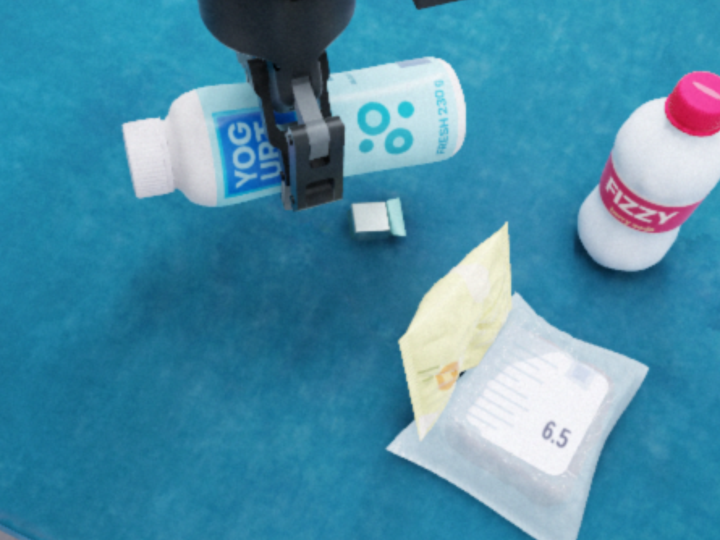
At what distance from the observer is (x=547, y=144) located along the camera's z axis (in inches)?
26.44

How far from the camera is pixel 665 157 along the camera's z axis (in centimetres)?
52.2

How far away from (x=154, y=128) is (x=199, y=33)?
9.05 inches

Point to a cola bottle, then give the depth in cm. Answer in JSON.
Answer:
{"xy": [678, 172], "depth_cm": 52.3}

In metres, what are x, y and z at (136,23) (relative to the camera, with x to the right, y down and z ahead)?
(-0.168, -0.186, 0.698)

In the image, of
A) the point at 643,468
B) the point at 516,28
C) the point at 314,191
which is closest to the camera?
the point at 314,191

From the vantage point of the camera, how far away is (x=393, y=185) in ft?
2.107

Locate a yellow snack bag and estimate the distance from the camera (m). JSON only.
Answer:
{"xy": [460, 316], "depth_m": 0.494}

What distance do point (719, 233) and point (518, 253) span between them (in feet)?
0.461

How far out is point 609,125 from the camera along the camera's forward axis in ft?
2.249

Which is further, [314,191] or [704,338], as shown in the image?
[704,338]

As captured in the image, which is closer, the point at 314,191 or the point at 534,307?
the point at 314,191

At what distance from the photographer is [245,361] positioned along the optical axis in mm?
566

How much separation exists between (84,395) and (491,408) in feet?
0.772

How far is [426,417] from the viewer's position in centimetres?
51.0

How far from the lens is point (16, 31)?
68.4cm

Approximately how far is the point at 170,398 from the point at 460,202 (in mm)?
235

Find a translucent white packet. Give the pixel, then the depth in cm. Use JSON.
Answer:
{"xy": [525, 413], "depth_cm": 52.8}

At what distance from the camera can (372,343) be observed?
0.580 m

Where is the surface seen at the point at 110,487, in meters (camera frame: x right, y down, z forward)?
(-0.139, 0.122, 0.521)
